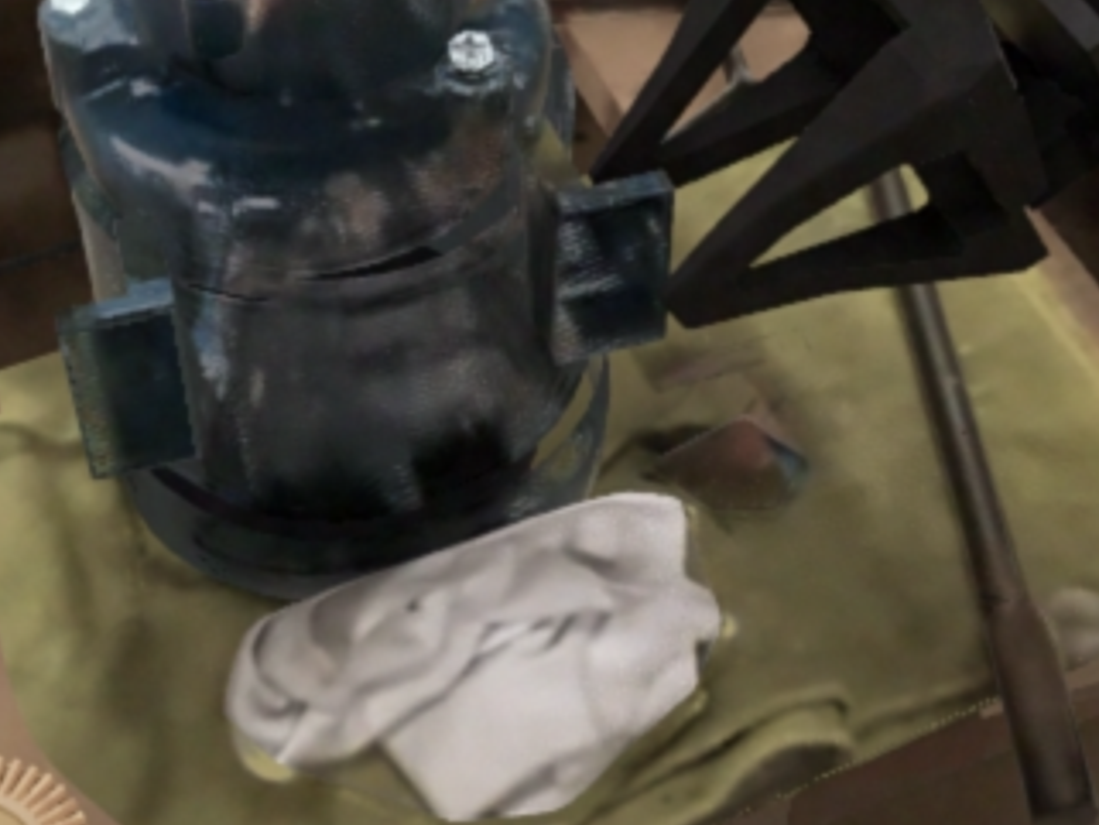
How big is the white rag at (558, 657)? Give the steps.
Actual size ≈ 11.2 cm
Opposite edges: (271, 757), (715, 603)
Size in the image = √((715 - 271)² + (757 - 603)²) = 470 px
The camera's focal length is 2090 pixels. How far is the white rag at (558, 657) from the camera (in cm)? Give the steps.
Depth = focal length · actual size / size in the image = 2090 · 11.2 / 470 = 49.8 cm
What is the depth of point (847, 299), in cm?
59.3
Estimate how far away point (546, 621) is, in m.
0.484
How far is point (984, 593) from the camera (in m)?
0.515
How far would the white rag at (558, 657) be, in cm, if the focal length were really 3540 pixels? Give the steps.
Depth = focal length · actual size / size in the image = 3540 · 11.2 / 470 = 84.4 cm
